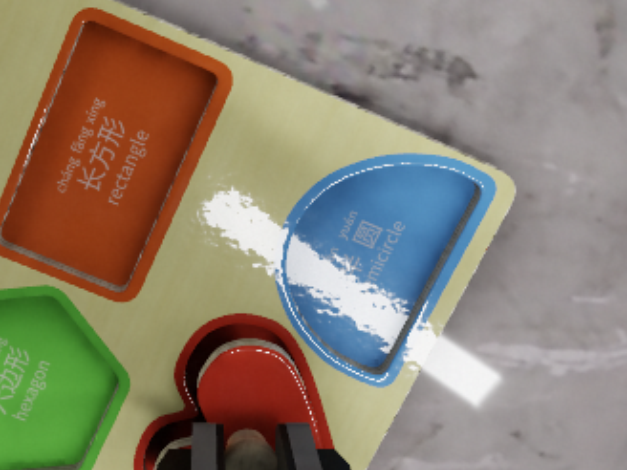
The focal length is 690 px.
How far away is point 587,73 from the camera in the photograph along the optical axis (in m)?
0.165

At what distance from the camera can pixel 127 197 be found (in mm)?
155

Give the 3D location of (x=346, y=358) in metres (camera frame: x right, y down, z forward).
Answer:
(0.006, 0.028, 0.177)

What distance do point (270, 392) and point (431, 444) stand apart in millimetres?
50

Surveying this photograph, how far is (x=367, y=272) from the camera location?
0.562 ft

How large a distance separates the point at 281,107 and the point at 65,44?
0.160 ft

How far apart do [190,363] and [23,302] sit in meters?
0.042

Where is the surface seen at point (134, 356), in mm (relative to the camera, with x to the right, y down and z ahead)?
(-43, 28, 165)

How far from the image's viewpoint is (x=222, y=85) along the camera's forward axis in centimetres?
14.6

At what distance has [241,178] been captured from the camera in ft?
0.506

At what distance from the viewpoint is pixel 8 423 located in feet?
0.558

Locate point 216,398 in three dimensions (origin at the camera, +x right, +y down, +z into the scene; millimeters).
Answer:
(-23, 36, 164)

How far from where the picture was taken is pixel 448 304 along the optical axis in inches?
6.82

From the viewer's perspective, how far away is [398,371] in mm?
177

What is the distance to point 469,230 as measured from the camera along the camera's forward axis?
0.167 metres
